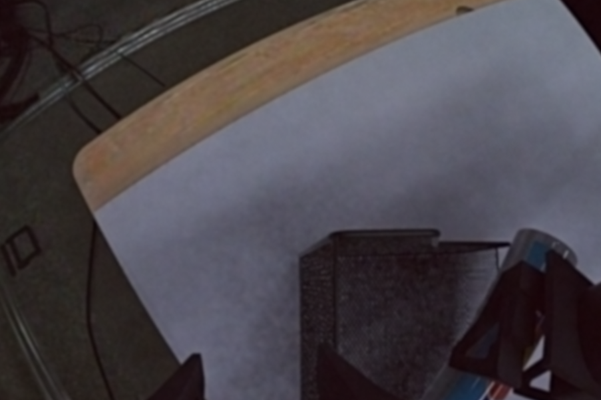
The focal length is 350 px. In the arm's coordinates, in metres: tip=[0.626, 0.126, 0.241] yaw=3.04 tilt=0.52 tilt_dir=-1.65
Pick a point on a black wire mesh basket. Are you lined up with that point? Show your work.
Black wire mesh basket: at (400, 236)
Where the gripper would land: (259, 311)
Error right in the picture ≈ 0.064 m
Error up in the picture ≈ 0.046 m
Picture right, in the arm's axes = (cos(yaw), sin(yaw)) = (cos(3.04), sin(3.04)) = (-0.995, 0.101)
Picture up, in the arm's axes = (-sin(yaw), cos(yaw)) = (-0.101, -0.995)
Move = error right · picture right + error up · picture up = 0.064 · (-0.995, 0.101) + 0.046 · (-0.101, -0.995) = (-0.068, -0.039) m
Goal = tip + move = (0.626, 0.126) + (-0.068, -0.039) = (0.558, 0.087) m
Distance to move = √((-0.068)² + (-0.039)²) = 0.078 m
Lined up (within 0.02 m)? 0.078 ≥ 0.02, so no
